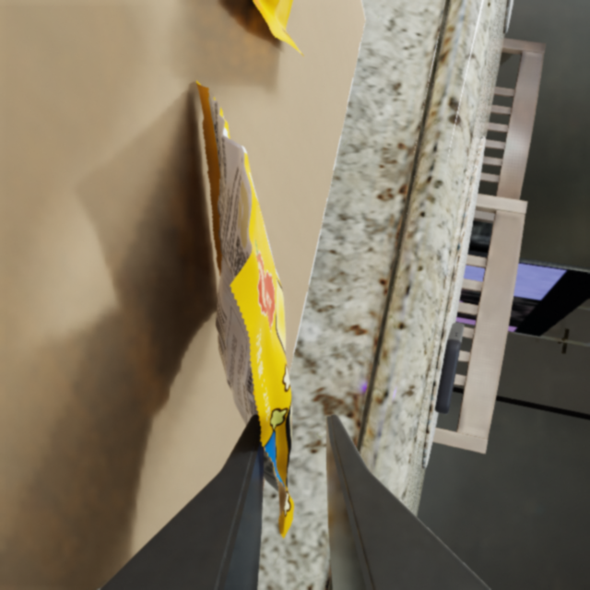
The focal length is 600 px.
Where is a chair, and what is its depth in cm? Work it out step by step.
Location: (482, 358)
Opposite edges: (459, 447), (504, 198)
Size in pixels = sqrt((504 - 459)^2 + (447 - 198)^2) = 253 px
Physical size: about 46.0 cm
Depth = focal length * physical size / size in pixels = 600 * 46.0 / 253 = 109.1 cm
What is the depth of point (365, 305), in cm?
42.2
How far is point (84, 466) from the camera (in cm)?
17.1
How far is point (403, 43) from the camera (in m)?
0.454
